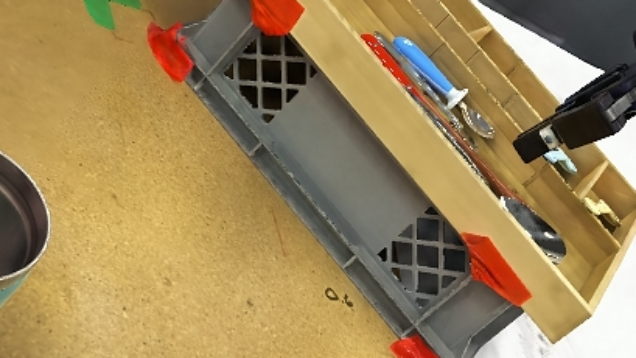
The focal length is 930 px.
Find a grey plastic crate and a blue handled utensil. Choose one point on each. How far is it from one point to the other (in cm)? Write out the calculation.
Grey plastic crate: at (328, 184), depth ≈ 81.6 cm
Blue handled utensil: at (415, 61), depth ≈ 86.8 cm
Difference in the image plane ≈ 13.3 cm
Depth difference = 86.8 − 81.6 = 5.2 cm
Total distance = √(difference in the image plane² + depth difference²) = √(13.3² + 5.2²) = 14.3 cm
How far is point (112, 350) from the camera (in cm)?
58.5
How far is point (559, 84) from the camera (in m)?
1.46
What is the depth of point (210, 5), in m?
0.95
